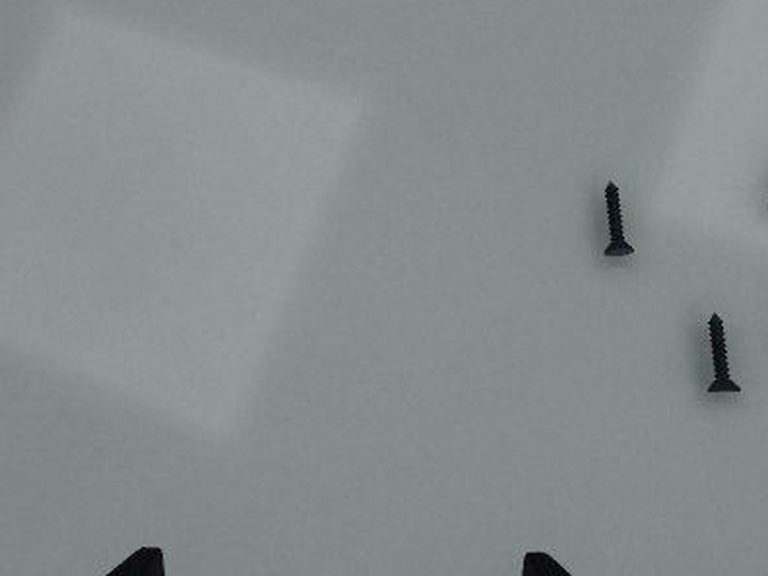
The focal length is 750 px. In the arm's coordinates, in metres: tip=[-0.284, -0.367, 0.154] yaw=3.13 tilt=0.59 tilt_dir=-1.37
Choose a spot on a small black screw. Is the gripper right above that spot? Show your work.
Small black screw: at (724, 371)
Going straight down, the gripper lands at: (395, 516)
Offset right in the picture ≈ 0.078 m
Offset up in the picture ≈ 0.035 m
Picture right, in the arm's axes = (cos(yaw), sin(yaw)) = (cos(3.13), sin(3.13)) = (-1.000, 0.012)
Picture up, in the arm's axes = (-sin(yaw), cos(yaw)) = (-0.012, -1.000)
Move = offset right × picture right + offset up × picture up = 0.078 × (-1.000, 0.012) + 0.035 × (-0.012, -1.000) = (-0.078, -0.034) m
New position = tip + move = (-0.284, -0.367) + (-0.078, -0.034) = (-0.362, -0.401) m
Distance to move = √((-0.078)² + (-0.034)²) = 0.085 m
Lined up (within 0.02 m)? 0.085 ≥ 0.02, so no
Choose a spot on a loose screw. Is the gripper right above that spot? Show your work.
Loose screw: at (611, 194)
Going straight down, the gripper lands at: (395, 516)
Offset right in the picture ≈ 0.055 m
Offset up in the picture ≈ 0.079 m
Picture right, in the arm's axes = (cos(yaw), sin(yaw)) = (cos(3.13), sin(3.13)) = (-1.000, 0.012)
Picture up, in the arm's axes = (-sin(yaw), cos(yaw)) = (-0.012, -1.000)
Move = offset right × picture right + offset up × picture up = 0.055 × (-1.000, 0.012) + 0.079 × (-0.012, -1.000) = (-0.056, -0.078) m
New position = tip + move = (-0.284, -0.367) + (-0.056, -0.078) = (-0.340, -0.445) m
Distance to move = √((-0.056)² + (-0.078)²) = 0.096 m
Lined up (within 0.02 m)? 0.096 ≥ 0.02, so no
